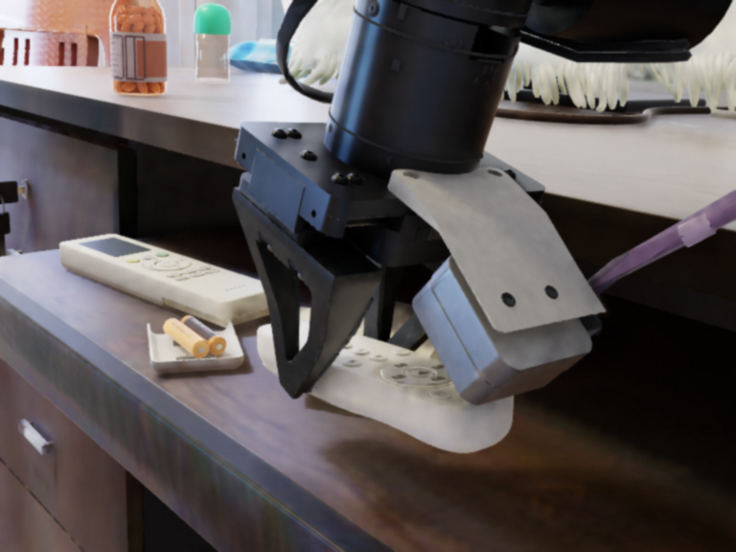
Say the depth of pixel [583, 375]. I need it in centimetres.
47.9

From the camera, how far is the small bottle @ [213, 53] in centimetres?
89.7

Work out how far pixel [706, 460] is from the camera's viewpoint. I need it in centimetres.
38.7

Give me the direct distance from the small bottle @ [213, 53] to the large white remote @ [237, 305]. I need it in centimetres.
46.8

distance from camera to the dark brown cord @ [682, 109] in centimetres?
79.4

